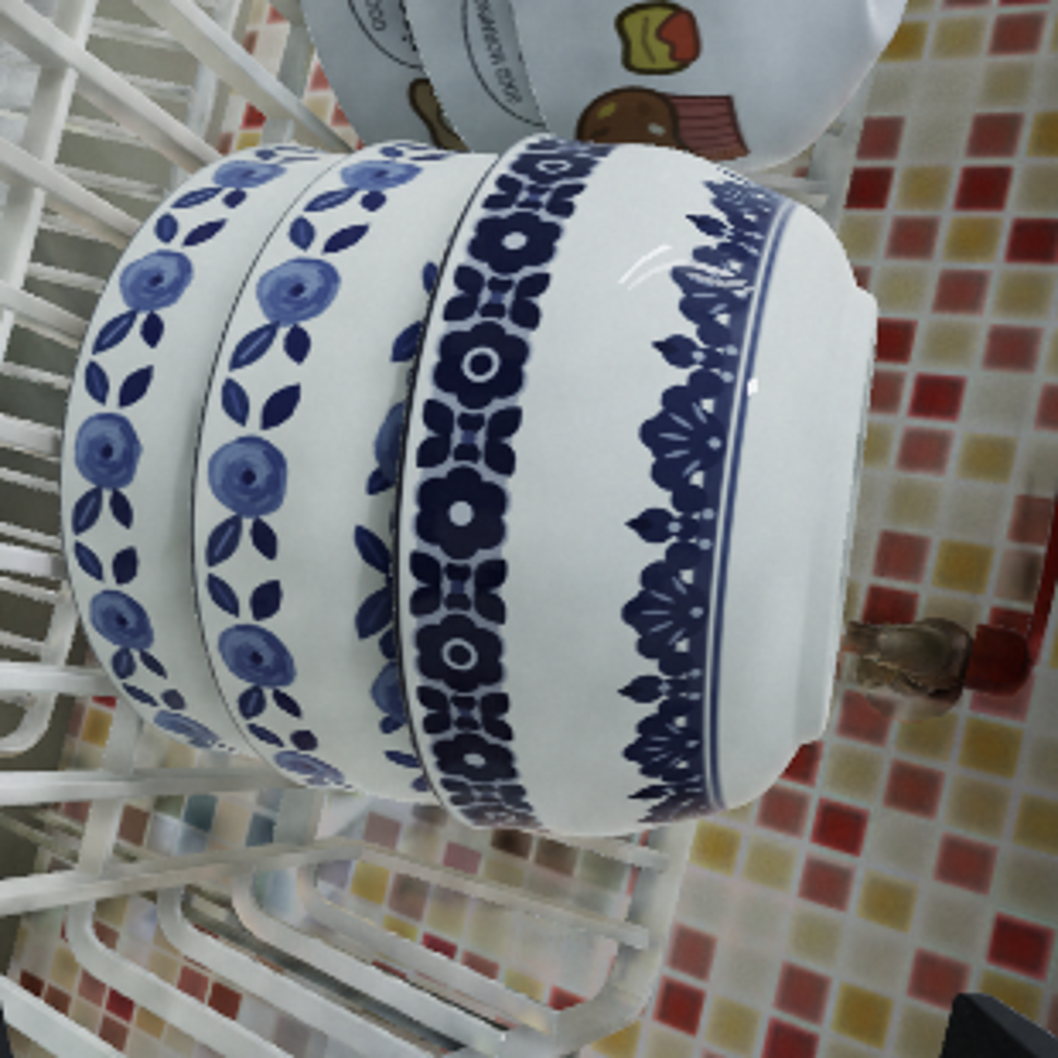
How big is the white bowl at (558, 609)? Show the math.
Physical size ≈ 12.7 cm
Edge pixels: (588, 835), (664, 146)
Size in pixels = √((664 - 588)² + (835 - 146)²) = 693 px
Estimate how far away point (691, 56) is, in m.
0.208
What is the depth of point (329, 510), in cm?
17.4
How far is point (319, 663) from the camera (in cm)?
18.5
